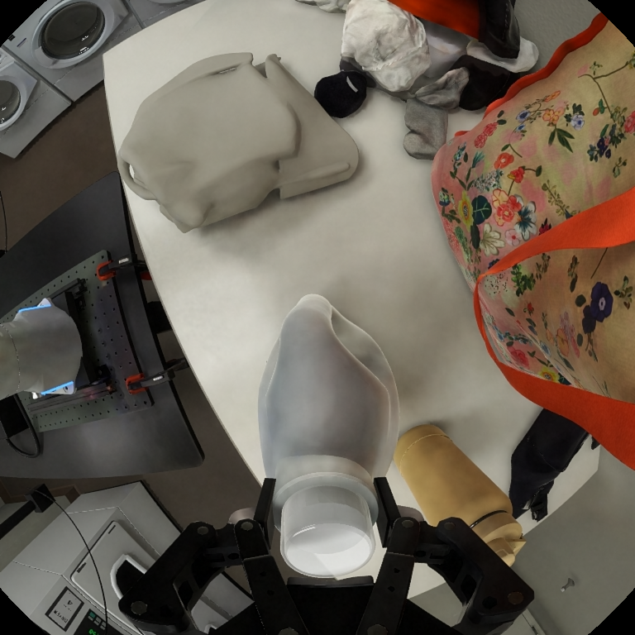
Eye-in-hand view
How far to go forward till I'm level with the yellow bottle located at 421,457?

approximately 18.0 centimetres

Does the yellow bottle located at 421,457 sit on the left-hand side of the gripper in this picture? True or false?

false

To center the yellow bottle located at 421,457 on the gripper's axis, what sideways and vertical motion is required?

right: 13.4 centimetres, then down: 10.1 centimetres

